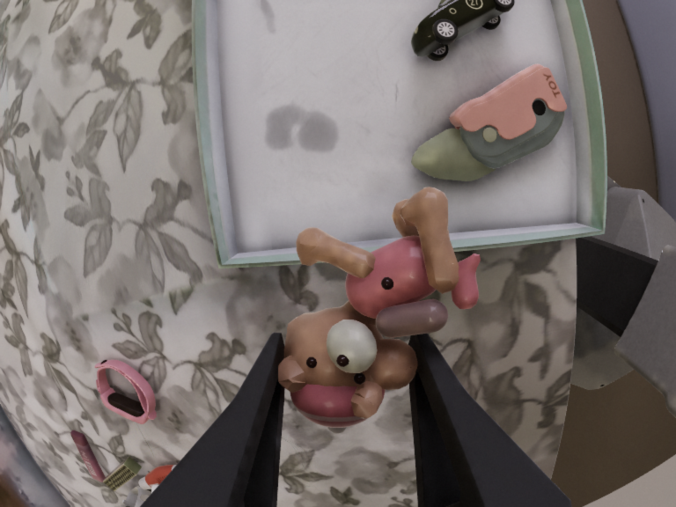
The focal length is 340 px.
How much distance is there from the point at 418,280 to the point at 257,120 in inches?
5.89

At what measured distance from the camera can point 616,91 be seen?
2.605ft

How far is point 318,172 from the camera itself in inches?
7.74

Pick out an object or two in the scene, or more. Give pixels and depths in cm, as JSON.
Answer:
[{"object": "black toy car", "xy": [429, 43], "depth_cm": 15.2}, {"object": "patterned rectangular block", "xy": [126, 469], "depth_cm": 26.1}, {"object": "pink band watch", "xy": [108, 398], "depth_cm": 23.6}, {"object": "pink green toy", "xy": [480, 128], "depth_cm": 17.0}, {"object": "toy figurine", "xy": [390, 288], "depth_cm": 9.4}, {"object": "pink rectangular bar", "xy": [93, 471], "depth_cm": 27.6}]

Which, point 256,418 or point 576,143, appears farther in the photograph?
point 576,143

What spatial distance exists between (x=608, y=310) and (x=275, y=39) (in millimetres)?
537

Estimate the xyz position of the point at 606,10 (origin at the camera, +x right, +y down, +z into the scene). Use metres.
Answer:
(0.944, -0.854, 0.720)

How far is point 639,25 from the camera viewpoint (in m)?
0.643

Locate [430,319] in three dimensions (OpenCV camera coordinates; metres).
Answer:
(0.024, 0.017, 0.086)

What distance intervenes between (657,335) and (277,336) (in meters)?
0.444

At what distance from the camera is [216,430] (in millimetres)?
71

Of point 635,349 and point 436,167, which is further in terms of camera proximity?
point 635,349

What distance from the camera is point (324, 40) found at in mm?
177

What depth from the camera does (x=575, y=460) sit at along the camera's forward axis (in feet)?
3.758

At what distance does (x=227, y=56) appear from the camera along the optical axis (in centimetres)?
18.2

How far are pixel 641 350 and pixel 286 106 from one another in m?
0.467

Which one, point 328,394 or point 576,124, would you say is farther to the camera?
point 576,124

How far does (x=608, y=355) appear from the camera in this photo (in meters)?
0.558
